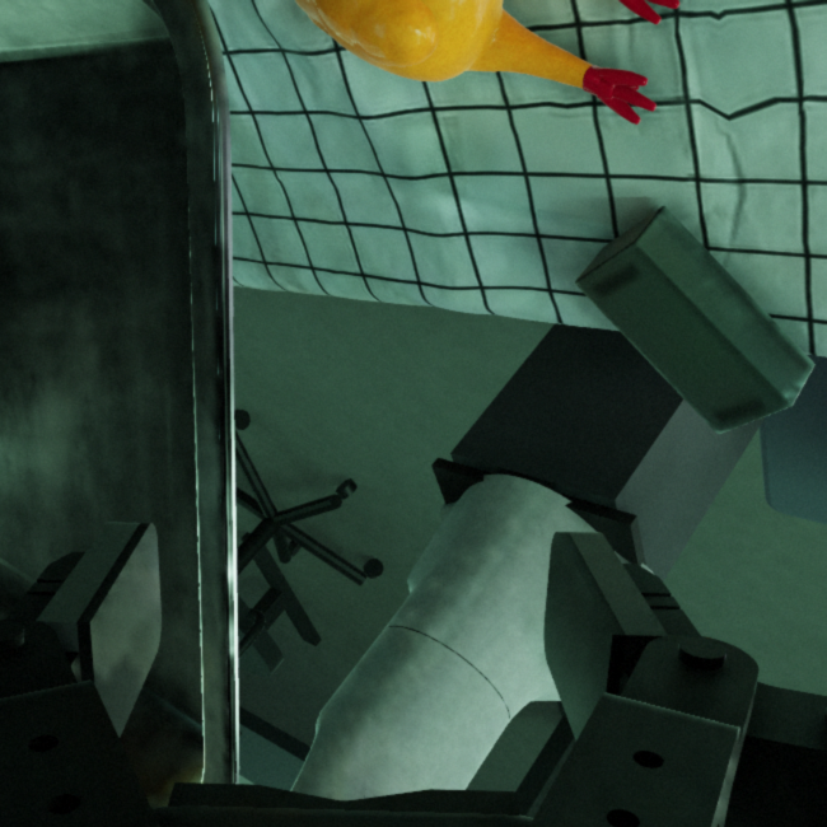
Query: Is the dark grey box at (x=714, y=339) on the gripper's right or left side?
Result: right
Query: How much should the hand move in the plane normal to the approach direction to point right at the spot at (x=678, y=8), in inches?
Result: 5.1 inches to the right and 4.8 inches up
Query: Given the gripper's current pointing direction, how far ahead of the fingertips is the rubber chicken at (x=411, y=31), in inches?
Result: 12.2 inches
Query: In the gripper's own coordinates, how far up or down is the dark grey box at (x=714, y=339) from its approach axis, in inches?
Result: 0.8 inches down
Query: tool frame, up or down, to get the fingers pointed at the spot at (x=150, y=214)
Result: up
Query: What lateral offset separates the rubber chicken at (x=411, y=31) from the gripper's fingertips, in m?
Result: 0.020 metres to the right
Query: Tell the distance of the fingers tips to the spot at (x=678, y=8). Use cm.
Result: 35.6 centimetres
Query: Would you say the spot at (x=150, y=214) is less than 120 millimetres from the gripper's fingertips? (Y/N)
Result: Y
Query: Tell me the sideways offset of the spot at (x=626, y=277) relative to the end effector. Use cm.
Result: 12.8 centimetres to the right
